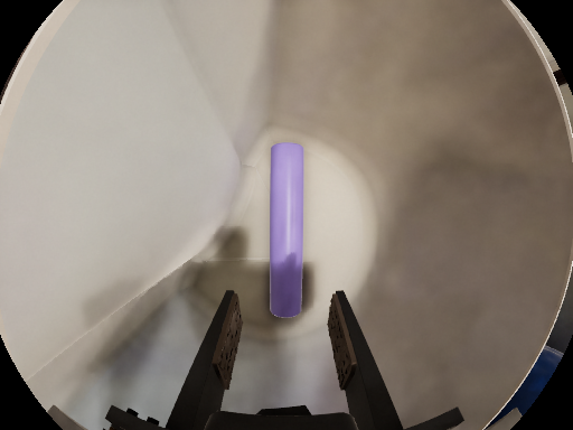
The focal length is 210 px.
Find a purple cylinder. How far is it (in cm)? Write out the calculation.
Pixel: (285, 221)
Edges: (269, 230), (303, 230)
Size in the image = 303 - 269 = 34 px
Physical size ≈ 3.1 cm
Depth = focal length * physical size / size in the image = 210 * 3.1 / 34 = 19.1 cm
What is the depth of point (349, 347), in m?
0.070
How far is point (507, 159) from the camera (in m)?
0.069
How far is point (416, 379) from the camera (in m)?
0.103
